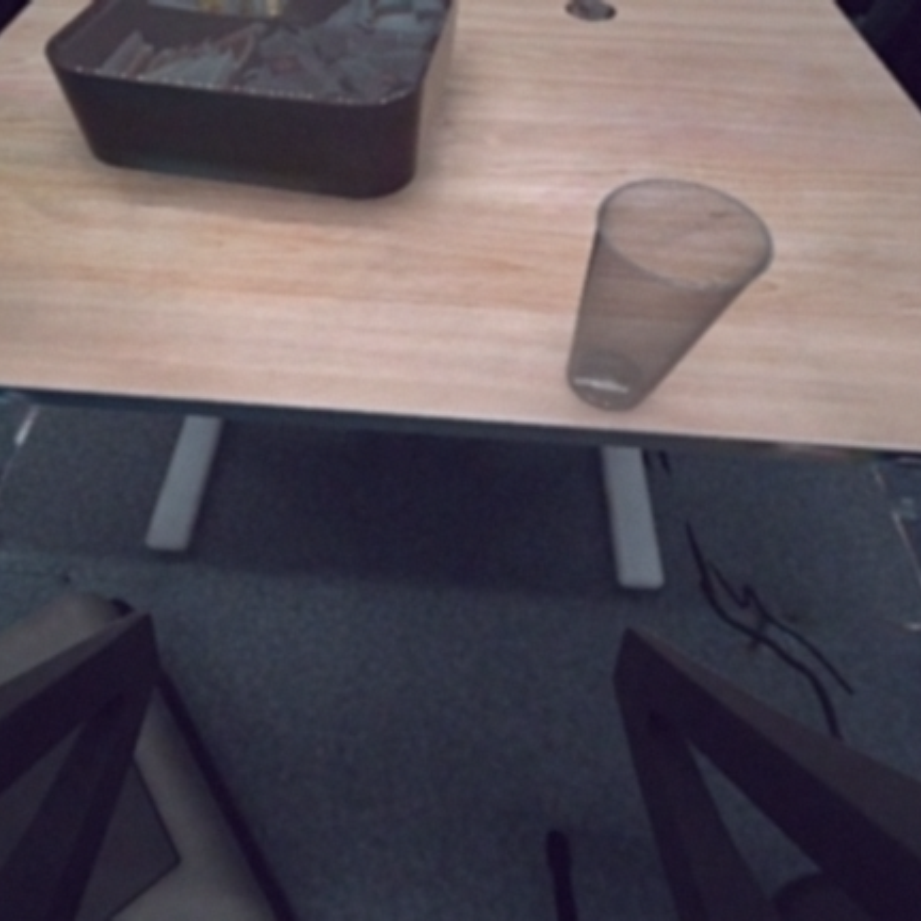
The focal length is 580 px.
Fingertips to the brown tea box seen at x=137, y=124: how far in millimeters? Answer: 411 millimetres
Fingertips to the clear cup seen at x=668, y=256: how far in millimeters? Answer: 255 millimetres
Fingertips to pixel x=877, y=414: how far in millimeters? Answer: 330 millimetres
Fingertips to pixel x=523, y=146: how far in millimeters? Answer: 440 millimetres
Fingertips to pixel x=416, y=386: how far in millimeters? Answer: 215 millimetres
